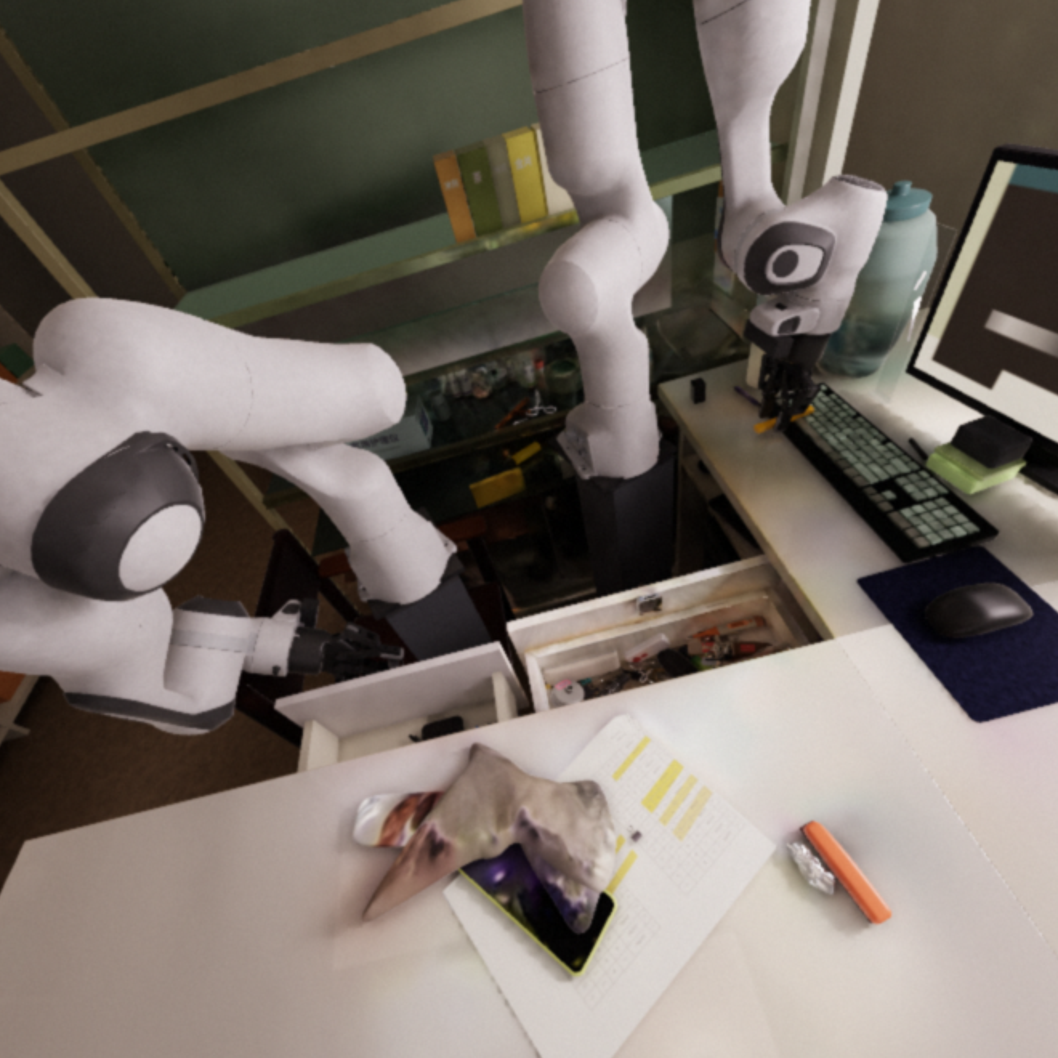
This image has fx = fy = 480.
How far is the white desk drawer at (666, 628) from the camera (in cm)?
79.5
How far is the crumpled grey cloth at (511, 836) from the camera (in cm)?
53.2
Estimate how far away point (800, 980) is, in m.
0.435
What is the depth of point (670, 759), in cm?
57.4
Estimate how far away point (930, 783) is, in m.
0.508
